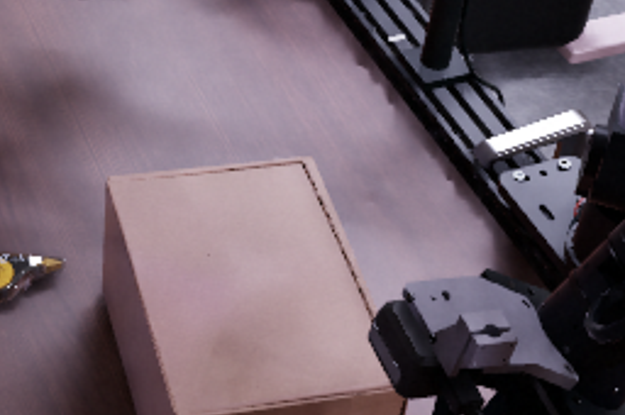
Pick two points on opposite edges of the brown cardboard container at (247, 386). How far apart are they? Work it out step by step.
True span: about 16.4 cm
Edges: (122, 366), (370, 297)
Apparent span = sqrt((370 - 122)^2 + (366 - 297)^2) = 257 px
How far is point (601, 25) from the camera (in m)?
2.530
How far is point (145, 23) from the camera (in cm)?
126.3
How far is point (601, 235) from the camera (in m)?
0.995
